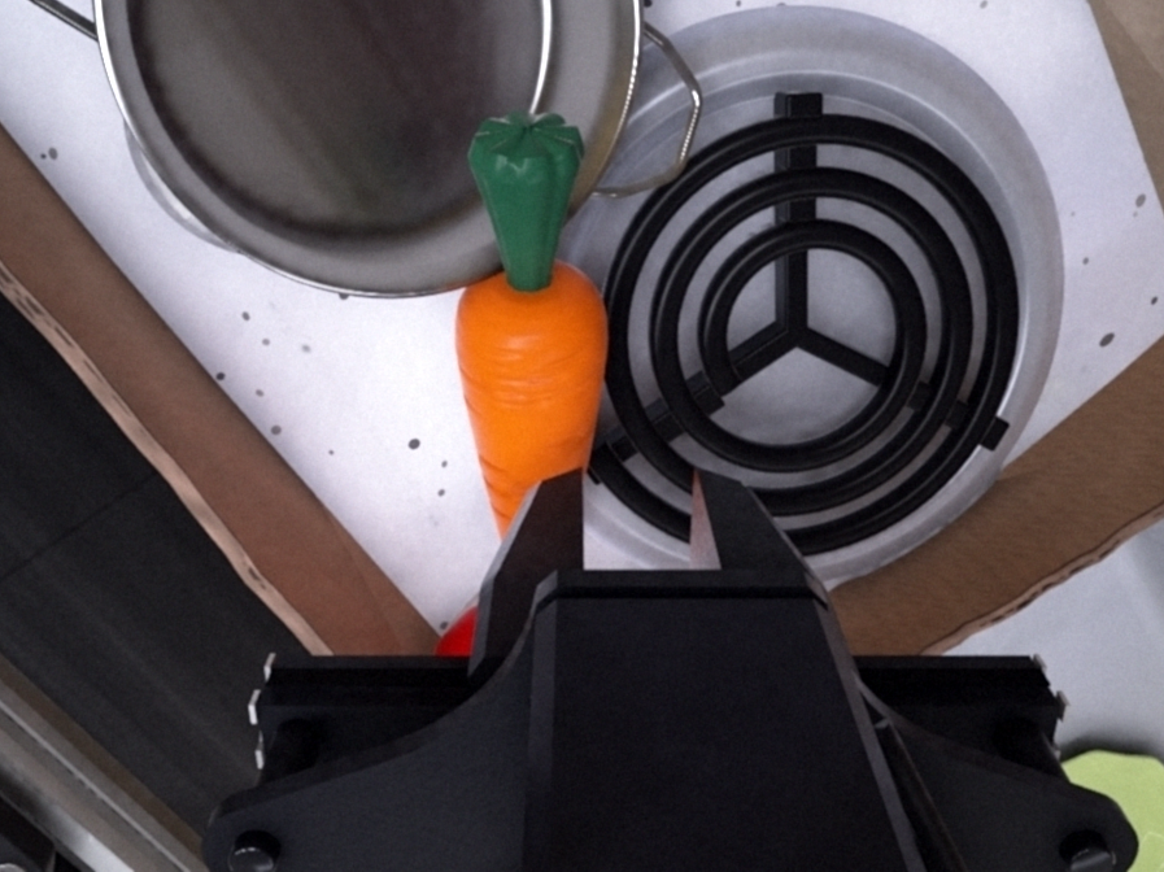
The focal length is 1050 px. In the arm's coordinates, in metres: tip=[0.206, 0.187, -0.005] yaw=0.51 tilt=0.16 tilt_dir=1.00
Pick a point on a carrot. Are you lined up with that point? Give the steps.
Carrot: at (531, 178)
Where the gripper would land: (579, 396)
Gap right in the image ≈ -0.016 m
Gap up in the image ≈ 0.058 m
Image right, in the arm's axes = (cos(yaw), sin(yaw)) = (cos(0.51), sin(0.51)) = (0.873, 0.488)
Image up, in the arm's axes = (-sin(yaw), cos(yaw)) = (-0.488, 0.873)
Move = gap right * image right + gap up * image up = -0.016 * (0.873, 0.488) + 0.058 * (-0.488, 0.873) = (-0.042, 0.043) m
Goal = tip + move = (0.206, 0.187) + (-0.042, 0.043) = (0.164, 0.230) m
Distance to move = sqrt((-0.042)^2 + 0.043^2) = 0.060 m
Lined up (within 0.02 m)? 0.060 >= 0.02, so no
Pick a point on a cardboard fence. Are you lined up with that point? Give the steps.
Cardboard fence: at (1086, 527)
Where the gripper would land: (579, 396)
Gap right in the image ≈ 0.110 m
Gap up in the image ≈ -0.026 m
Image right, in the arm's axes = (cos(yaw), sin(yaw)) = (cos(0.51), sin(0.51)) = (0.873, 0.488)
Image up, in the arm's axes = (-sin(yaw), cos(yaw)) = (-0.488, 0.873)
Move = gap right * image right + gap up * image up = 0.110 * (0.873, 0.488) + (-0.026) * (-0.488, 0.873) = (0.109, 0.031) m
Goal = tip + move = (0.206, 0.187) + (0.109, 0.031) = (0.315, 0.218) m
Distance to move = sqrt(0.109^2 + 0.031^2) = 0.113 m
Lined up (within 0.02 m)? 0.113 >= 0.02, so no
